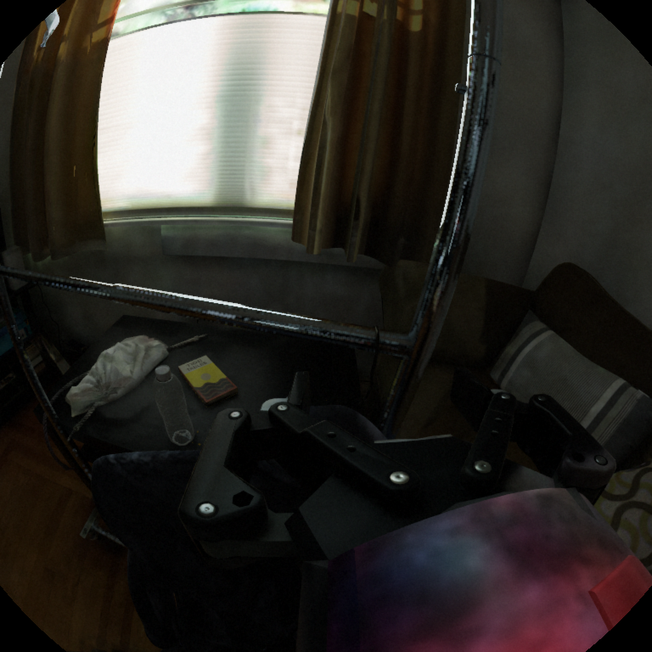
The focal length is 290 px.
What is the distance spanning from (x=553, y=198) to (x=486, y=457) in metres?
1.749

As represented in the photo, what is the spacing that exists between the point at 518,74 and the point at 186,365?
1876mm

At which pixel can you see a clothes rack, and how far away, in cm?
(473, 139), 14.3 cm

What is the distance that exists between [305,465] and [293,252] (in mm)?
1118

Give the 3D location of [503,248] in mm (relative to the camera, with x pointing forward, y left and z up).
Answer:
(1269, -927, 407)

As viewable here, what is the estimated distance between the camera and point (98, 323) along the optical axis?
4.013ft

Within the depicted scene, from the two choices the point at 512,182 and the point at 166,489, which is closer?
the point at 166,489

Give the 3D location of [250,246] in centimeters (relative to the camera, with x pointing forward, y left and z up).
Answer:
(111.9, 31.2, 32.6)

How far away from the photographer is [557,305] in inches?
33.34

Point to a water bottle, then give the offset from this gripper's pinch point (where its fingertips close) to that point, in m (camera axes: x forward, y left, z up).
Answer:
(174, 393), offset (0.302, 0.313, -0.094)

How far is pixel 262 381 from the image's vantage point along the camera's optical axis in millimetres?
762

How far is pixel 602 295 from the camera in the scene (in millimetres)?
699

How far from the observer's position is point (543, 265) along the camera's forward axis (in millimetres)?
1243

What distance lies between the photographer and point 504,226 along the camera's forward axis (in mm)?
1203

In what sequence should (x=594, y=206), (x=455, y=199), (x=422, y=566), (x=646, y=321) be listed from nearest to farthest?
1. (x=422, y=566)
2. (x=455, y=199)
3. (x=646, y=321)
4. (x=594, y=206)

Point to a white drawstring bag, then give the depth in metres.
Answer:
(127,371), 0.645 metres

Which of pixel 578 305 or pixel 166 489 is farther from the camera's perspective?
pixel 578 305

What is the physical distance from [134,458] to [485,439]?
232 millimetres

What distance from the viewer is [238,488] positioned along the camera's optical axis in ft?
0.223

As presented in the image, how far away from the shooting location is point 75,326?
1.211 meters
